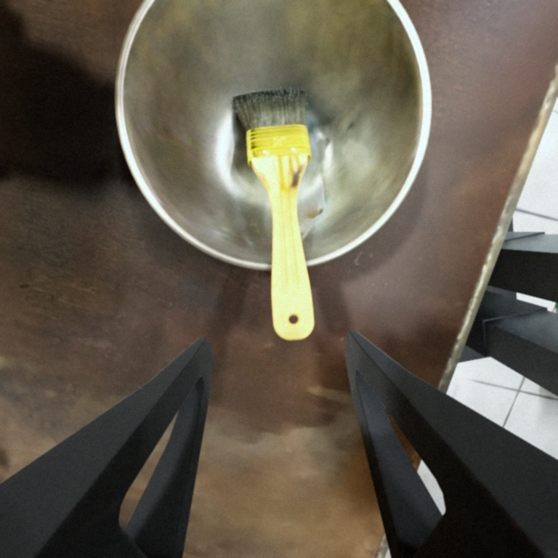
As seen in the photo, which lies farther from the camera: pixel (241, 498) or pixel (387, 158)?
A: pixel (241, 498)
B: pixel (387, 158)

A

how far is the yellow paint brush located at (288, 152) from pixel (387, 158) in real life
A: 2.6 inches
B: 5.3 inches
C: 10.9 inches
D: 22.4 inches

A

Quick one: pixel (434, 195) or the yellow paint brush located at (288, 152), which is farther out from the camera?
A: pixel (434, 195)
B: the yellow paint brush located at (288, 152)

A

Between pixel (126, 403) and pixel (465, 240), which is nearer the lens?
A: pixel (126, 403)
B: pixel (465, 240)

A

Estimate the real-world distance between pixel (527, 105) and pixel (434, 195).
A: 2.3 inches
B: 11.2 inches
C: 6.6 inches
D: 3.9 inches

D

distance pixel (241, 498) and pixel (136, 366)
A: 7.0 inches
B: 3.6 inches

A

